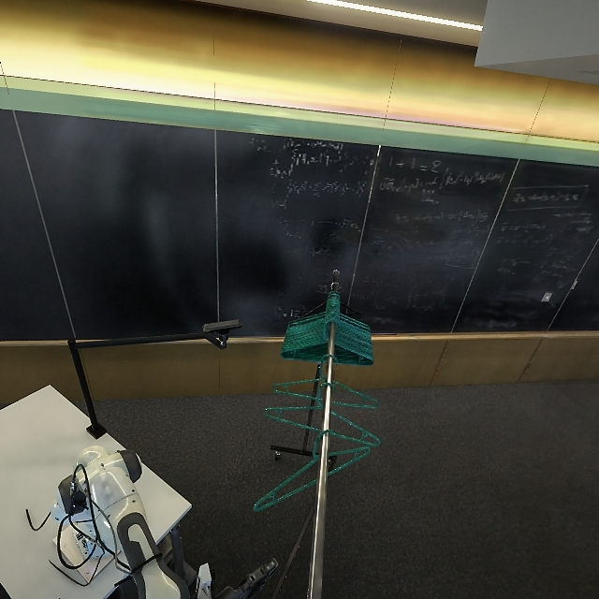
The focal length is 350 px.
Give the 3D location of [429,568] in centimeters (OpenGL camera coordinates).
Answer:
(79.2, -164.3, -212.4)

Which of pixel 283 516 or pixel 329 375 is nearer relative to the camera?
pixel 329 375

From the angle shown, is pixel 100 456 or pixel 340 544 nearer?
pixel 100 456

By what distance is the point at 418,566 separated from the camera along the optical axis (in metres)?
2.127

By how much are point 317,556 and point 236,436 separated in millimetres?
2237

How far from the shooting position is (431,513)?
2.419 metres

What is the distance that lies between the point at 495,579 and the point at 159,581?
2.295 meters

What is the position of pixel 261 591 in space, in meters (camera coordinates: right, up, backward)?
(-0.212, -1.629, -1.944)

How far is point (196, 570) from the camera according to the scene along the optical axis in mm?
1995

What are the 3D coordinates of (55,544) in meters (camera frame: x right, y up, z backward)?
(-0.970, -0.974, -1.384)

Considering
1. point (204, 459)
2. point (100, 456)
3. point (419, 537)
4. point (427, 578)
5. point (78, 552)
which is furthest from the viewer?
point (204, 459)

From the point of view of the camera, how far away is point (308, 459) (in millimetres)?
2685

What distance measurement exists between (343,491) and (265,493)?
0.554 m

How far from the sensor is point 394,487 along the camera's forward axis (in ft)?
8.392

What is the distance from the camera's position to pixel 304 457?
8.843 feet

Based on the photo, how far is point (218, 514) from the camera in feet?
7.448

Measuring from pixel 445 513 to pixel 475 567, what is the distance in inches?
12.95

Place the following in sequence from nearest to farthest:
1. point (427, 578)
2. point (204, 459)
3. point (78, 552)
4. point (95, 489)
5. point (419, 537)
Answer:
1. point (95, 489)
2. point (78, 552)
3. point (427, 578)
4. point (419, 537)
5. point (204, 459)

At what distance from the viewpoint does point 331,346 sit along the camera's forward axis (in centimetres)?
130.7

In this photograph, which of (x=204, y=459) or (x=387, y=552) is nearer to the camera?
(x=387, y=552)

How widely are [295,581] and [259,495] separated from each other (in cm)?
54.6

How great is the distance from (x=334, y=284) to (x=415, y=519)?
1.797 metres

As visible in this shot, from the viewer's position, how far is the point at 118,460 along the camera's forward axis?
1030 mm
